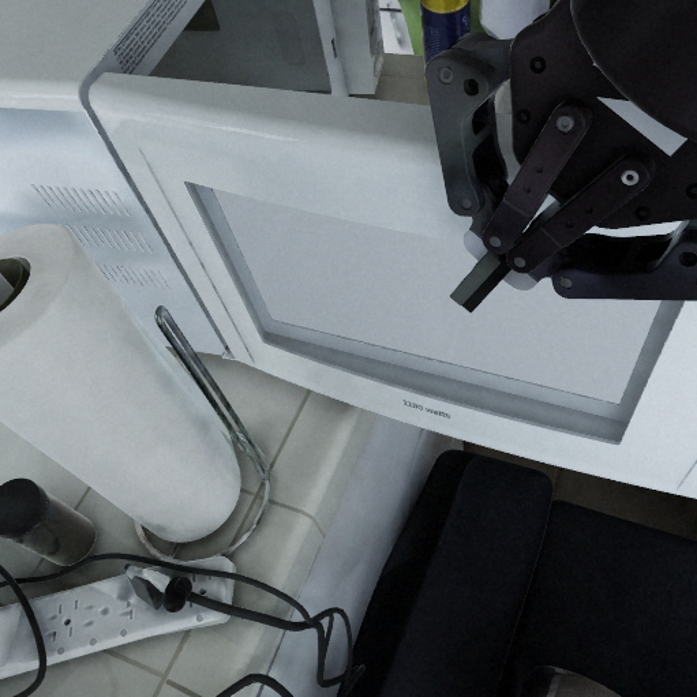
whether the cord at (x=105, y=557) is farther from the viewer than the spot at (x=461, y=591)
(yes/no) -> no
whether the paper towel roll at (x=87, y=383) is farther from the viewer than the spice jar at (x=33, y=506)
(yes/no) -> no
whether the spot at (x=113, y=87) is farther from the viewer than the spot at (x=169, y=213)
(yes/no) -> no
whether the spot at (x=102, y=626) is farther from the viewer than the spot at (x=630, y=669)
(yes/no) -> no
